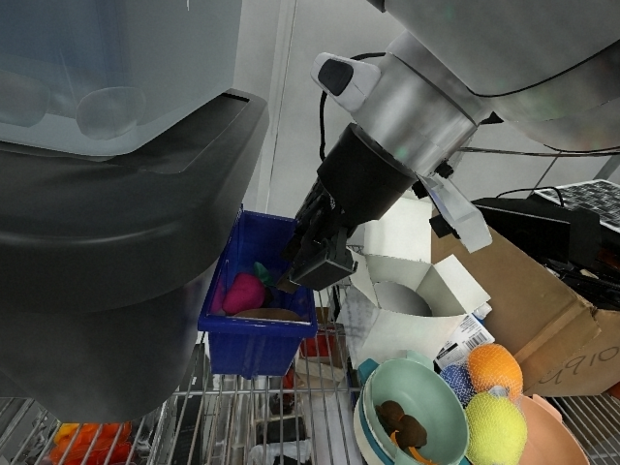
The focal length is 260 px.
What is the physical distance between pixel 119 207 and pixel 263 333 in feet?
0.64

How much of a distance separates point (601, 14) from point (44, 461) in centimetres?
103.8

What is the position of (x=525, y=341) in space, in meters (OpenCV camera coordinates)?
(0.326, 0.164, 0.380)

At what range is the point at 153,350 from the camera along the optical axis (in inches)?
9.72

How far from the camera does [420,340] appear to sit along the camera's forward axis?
0.38 metres

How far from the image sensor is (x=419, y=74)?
158mm

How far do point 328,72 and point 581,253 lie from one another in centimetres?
48.2

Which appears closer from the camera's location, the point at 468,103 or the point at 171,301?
the point at 468,103

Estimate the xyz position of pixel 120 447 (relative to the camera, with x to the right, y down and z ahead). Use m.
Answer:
(-0.394, 0.451, 0.575)

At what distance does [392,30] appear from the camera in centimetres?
94.2

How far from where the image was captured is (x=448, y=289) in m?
0.42

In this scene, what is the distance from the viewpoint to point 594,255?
1.243ft

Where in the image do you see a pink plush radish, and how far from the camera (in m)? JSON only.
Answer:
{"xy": [246, 294], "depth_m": 0.402}

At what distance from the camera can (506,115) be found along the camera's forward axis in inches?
4.50

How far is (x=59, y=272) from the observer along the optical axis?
13.2 cm

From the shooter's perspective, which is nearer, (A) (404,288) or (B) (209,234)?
(B) (209,234)

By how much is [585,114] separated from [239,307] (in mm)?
395

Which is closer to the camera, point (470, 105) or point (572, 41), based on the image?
point (572, 41)
